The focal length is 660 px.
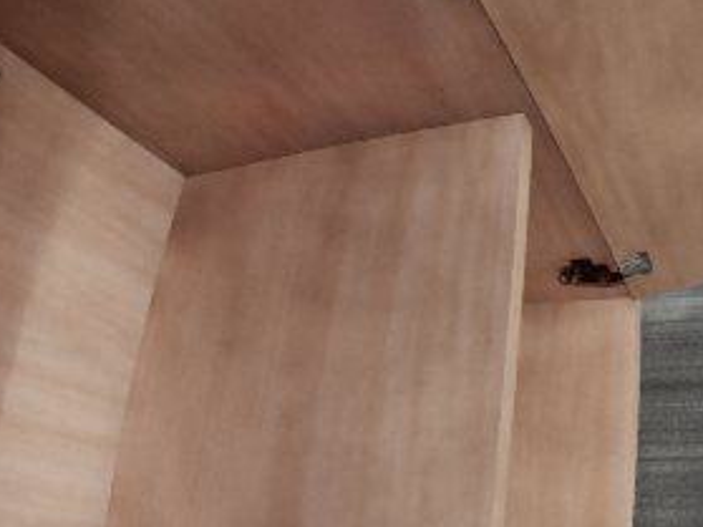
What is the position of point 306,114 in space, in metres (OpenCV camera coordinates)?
(-0.040, -0.127, 0.553)

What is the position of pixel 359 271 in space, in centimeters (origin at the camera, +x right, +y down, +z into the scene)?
(0.6, 0.6, 51.7)

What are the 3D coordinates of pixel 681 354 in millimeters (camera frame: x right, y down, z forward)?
(435, 122, 789)

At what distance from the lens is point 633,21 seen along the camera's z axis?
0.393m

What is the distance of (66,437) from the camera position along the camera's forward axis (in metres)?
0.550

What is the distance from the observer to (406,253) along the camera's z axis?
1.634 feet

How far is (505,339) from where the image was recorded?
0.426 m

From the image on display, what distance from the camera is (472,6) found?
399 mm

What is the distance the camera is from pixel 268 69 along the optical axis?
1.645 feet

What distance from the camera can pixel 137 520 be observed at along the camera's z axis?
54.7 centimetres

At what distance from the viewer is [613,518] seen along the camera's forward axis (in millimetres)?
713

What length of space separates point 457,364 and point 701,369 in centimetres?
51.0

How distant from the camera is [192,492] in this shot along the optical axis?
52.3cm
